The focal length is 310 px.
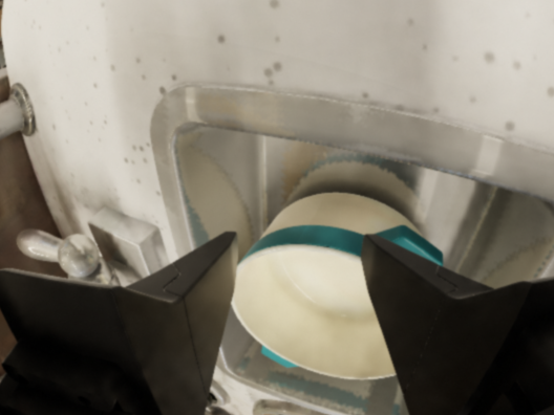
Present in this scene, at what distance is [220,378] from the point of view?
0.907 ft

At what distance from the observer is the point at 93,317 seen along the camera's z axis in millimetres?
37

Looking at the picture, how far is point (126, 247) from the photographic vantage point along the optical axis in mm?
165

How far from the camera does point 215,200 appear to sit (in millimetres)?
166

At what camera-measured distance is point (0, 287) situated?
0.037 meters

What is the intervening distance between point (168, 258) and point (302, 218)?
0.087 meters

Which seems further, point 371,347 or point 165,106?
point 371,347

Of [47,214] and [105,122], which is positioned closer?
[105,122]

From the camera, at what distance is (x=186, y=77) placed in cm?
11.0

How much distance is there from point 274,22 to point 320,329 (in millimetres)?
213

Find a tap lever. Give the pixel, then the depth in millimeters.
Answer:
(78,263), 137 millimeters

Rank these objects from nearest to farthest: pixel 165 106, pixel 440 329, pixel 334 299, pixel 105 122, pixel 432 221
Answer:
pixel 440 329
pixel 165 106
pixel 105 122
pixel 432 221
pixel 334 299

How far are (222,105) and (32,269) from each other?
265 mm

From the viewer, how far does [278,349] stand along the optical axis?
0.686 feet

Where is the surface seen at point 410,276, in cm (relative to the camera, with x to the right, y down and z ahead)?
(3.4, 1.8, 7.3)

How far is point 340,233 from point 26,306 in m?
0.126

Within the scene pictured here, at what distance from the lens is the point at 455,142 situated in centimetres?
8.1

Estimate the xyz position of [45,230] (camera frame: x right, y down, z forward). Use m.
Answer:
(-0.221, 0.022, 0.241)
